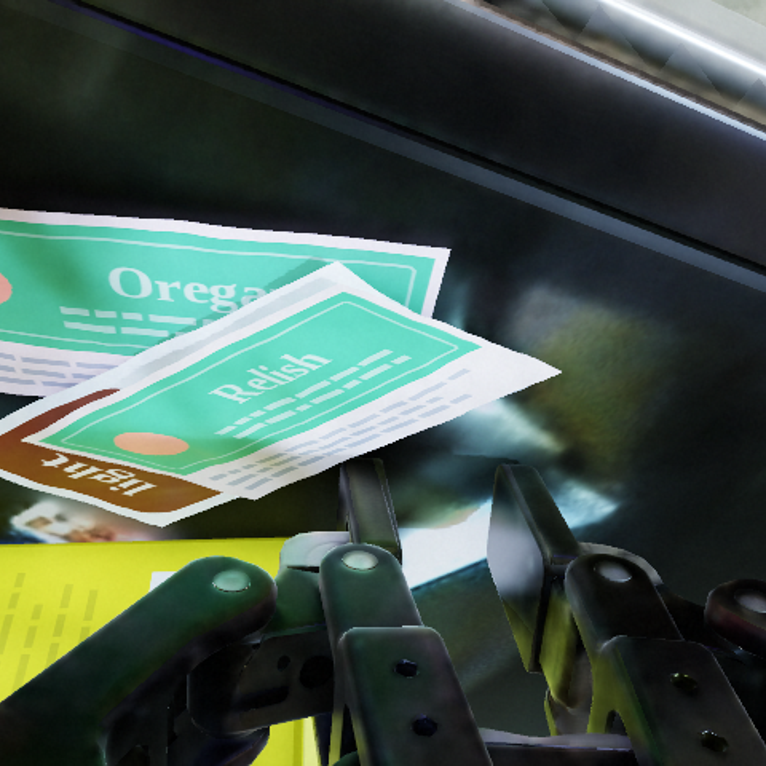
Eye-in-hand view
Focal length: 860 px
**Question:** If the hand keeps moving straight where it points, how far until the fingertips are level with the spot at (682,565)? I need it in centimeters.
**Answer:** 1.7 centimeters

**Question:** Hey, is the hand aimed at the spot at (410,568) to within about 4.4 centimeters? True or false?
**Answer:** True

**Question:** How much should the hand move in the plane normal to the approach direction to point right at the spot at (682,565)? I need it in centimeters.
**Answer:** 6.0 centimeters right, 2.4 centimeters down

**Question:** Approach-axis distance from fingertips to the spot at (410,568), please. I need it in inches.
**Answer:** 0.8 inches

